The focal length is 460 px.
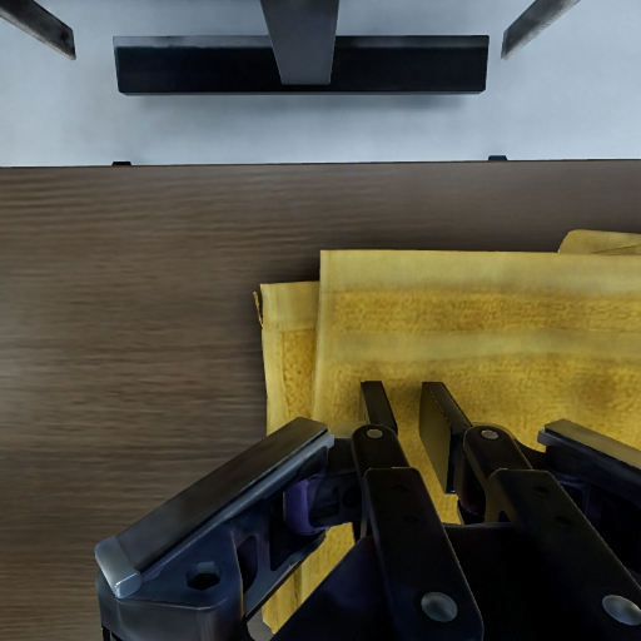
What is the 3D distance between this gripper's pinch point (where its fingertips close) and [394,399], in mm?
3

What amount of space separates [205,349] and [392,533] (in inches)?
4.47

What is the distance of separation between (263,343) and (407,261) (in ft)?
0.19

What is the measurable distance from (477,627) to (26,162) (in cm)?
99.1

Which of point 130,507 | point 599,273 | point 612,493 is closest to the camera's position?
point 612,493

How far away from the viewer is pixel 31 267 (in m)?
0.16

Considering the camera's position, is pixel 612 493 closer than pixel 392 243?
Yes

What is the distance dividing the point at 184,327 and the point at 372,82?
0.68m

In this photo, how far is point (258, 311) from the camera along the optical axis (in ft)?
0.53

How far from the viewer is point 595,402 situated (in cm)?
16.2

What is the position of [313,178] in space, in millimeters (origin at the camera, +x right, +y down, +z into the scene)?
(-2, -49, 159)

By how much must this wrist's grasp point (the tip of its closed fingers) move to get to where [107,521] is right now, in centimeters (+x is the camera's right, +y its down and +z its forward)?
(-11.8, 5.3, 2.5)

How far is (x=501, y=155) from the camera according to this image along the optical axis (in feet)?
2.65

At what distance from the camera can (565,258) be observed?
0.473 feet

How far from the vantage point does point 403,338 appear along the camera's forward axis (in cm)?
16.1

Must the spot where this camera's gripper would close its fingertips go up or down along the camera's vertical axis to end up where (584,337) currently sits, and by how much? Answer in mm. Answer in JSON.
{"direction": "up", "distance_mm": 25}

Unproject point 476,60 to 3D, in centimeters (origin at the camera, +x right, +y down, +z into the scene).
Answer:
(24.4, -40.6, 71.6)

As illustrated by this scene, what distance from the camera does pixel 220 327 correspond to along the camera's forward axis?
6.74 inches

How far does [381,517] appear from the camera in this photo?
8.2cm

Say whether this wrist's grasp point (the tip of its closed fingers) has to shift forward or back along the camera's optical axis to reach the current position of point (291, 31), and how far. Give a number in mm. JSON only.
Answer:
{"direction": "forward", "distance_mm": 332}

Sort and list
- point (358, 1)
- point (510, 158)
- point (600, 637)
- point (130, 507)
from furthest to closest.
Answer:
point (510, 158), point (358, 1), point (130, 507), point (600, 637)

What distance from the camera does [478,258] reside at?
150 millimetres

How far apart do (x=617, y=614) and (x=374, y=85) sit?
0.78 meters

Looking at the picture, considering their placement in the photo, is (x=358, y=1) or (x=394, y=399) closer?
(x=394, y=399)

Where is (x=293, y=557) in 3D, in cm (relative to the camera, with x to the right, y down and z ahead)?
(-0.6, 5.6, 10.9)

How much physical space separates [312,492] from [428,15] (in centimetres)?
88.1

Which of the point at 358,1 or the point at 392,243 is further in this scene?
the point at 358,1
